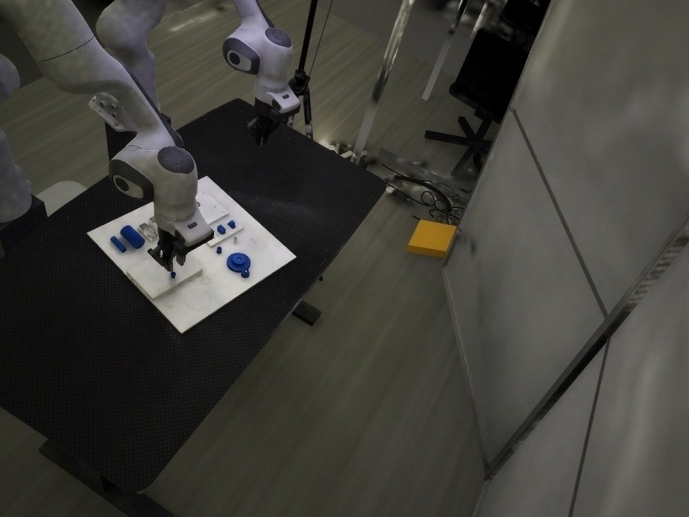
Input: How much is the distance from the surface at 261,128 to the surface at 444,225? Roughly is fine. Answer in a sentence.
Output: The distance is about 1.5 metres.
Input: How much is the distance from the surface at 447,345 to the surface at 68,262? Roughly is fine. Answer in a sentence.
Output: The distance is about 1.6 metres.
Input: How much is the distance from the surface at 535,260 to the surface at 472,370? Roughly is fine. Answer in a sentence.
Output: The distance is about 0.7 metres.
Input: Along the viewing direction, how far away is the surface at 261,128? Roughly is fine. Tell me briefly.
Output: Depth: 1.6 metres.
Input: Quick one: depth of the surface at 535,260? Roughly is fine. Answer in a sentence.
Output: Its depth is about 1.8 metres.
